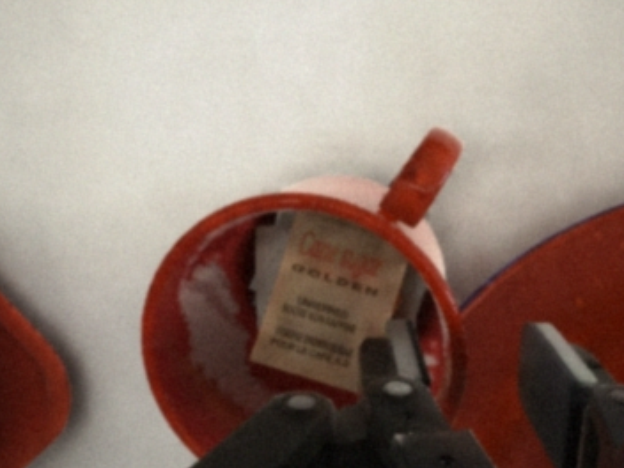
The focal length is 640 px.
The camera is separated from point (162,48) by 245 mm.
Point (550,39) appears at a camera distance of 218 mm.
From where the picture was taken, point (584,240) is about 209 mm away.
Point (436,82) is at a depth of 228 mm.
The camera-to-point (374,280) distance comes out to 217 mm.
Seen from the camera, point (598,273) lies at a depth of 214 mm.
